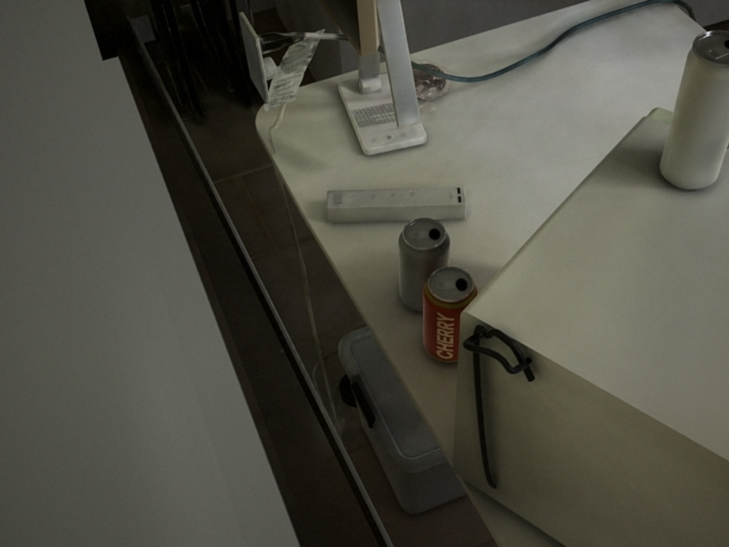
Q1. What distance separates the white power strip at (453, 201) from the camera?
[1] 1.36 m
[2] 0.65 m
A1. 1

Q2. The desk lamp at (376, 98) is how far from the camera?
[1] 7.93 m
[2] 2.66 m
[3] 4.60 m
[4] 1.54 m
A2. 4

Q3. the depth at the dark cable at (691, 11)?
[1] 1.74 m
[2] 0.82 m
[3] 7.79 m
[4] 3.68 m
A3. 1

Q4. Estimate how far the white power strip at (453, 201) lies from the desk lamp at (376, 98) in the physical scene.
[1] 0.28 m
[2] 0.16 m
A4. 1

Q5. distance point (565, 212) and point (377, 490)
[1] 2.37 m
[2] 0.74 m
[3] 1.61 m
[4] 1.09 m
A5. 4

